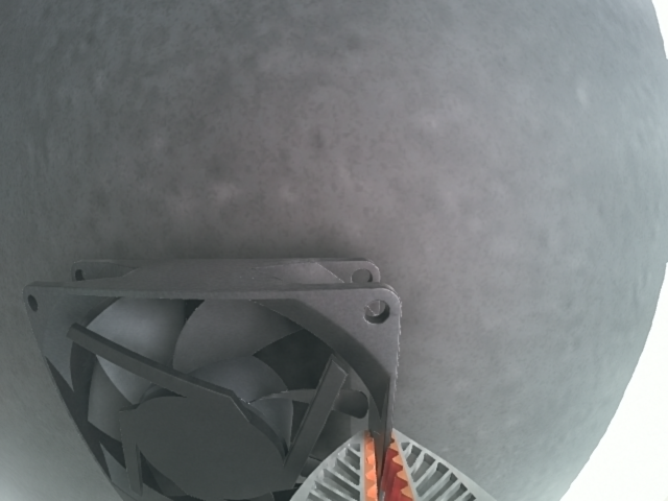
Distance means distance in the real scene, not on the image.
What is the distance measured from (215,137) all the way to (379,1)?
0.201 feet

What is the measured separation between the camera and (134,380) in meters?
0.066

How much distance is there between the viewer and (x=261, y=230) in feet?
0.279

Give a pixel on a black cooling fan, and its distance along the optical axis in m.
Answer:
(208, 437), 0.060 m

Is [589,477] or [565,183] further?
[589,477]

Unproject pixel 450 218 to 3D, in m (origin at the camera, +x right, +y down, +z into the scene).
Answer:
(0.033, -0.009, 0.085)

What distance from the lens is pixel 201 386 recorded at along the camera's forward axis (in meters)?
0.057

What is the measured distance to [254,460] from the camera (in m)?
0.062

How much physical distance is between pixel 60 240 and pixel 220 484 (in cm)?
9.9

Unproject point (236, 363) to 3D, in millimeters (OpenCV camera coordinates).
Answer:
(-25, 29, 74)

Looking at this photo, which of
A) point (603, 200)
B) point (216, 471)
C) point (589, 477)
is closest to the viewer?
point (216, 471)

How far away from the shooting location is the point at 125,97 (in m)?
0.074

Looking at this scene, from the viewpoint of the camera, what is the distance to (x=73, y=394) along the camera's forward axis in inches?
2.48

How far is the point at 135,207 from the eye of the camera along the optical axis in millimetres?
83

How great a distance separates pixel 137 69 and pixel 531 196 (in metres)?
0.129

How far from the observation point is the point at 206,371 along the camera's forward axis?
0.067 metres

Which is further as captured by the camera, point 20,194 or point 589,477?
point 589,477

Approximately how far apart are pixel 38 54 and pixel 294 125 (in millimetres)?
117
